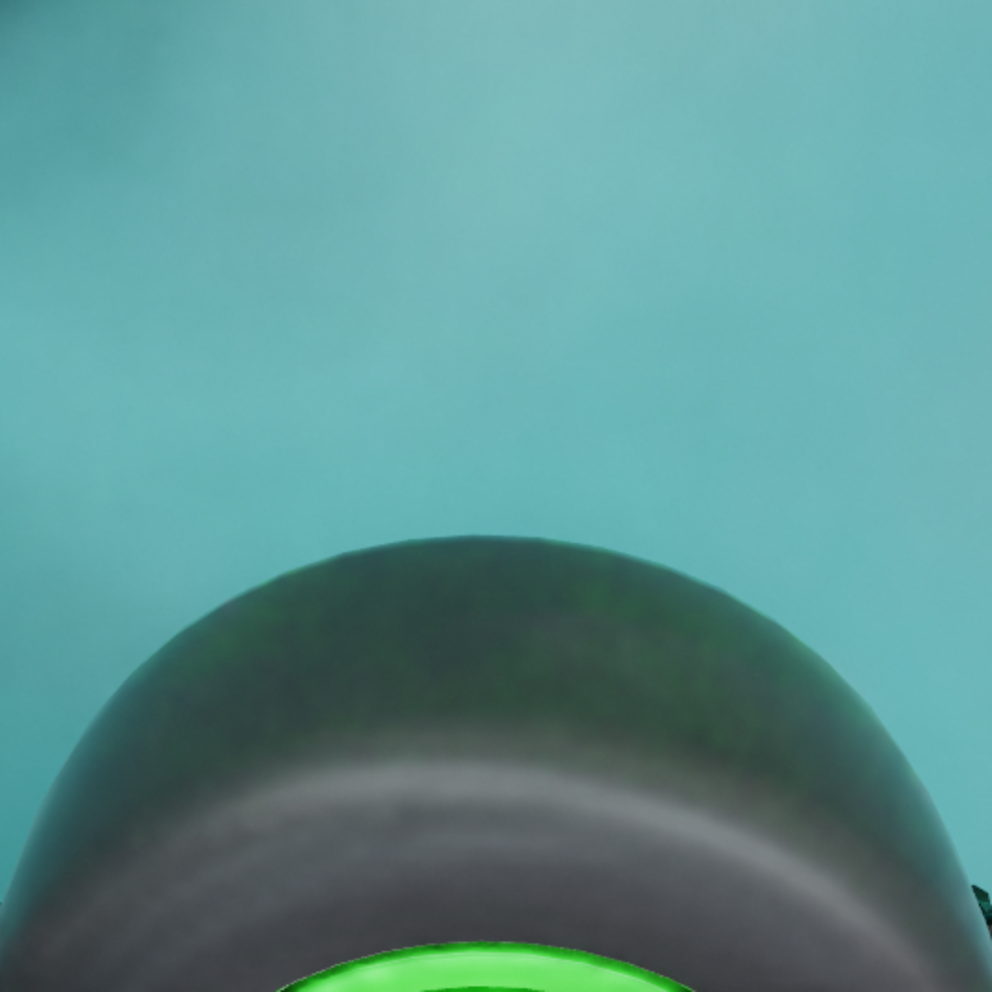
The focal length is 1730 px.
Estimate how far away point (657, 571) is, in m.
0.084
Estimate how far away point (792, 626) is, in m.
0.167
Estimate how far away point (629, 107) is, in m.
0.146
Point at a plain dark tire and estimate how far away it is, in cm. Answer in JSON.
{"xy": [408, 736], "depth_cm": 7.1}
